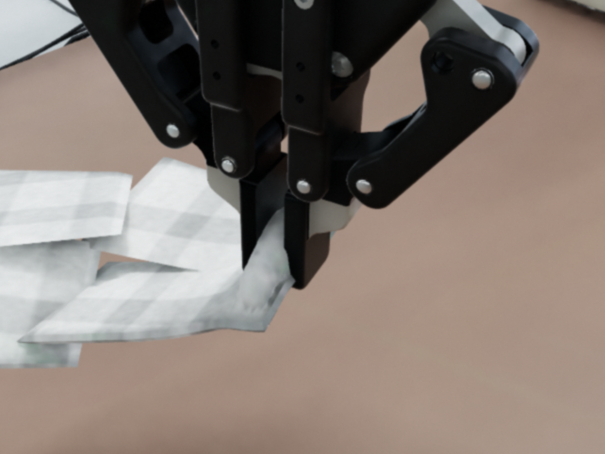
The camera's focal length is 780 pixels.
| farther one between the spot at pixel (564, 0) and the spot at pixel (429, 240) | the spot at pixel (564, 0) |
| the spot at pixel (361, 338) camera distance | 418 millimetres |
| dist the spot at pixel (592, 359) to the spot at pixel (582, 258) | 72 millimetres |
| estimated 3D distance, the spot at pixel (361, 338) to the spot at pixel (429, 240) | 83 millimetres |
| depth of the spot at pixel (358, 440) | 368 millimetres |
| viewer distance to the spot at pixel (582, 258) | 419 millimetres |
